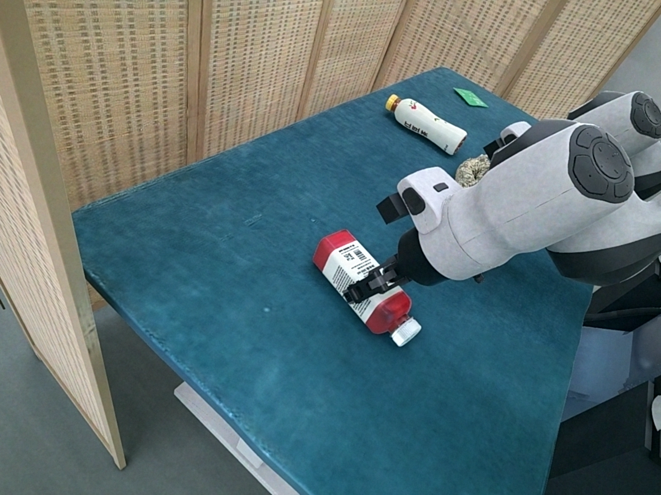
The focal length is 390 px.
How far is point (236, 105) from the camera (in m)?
1.090
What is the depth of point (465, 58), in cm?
152.2
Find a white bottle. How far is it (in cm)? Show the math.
Pixel: (447, 137)
Edges: (393, 103), (461, 145)
Apparent size = sqrt((461 - 393)^2 + (145 - 103)^2) = 80 px
Actual size ≈ 20.5 cm
Distance = focal length * actual size / apparent size = 390 * 20.5 / 80 = 99.9 cm
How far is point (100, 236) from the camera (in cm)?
53.8
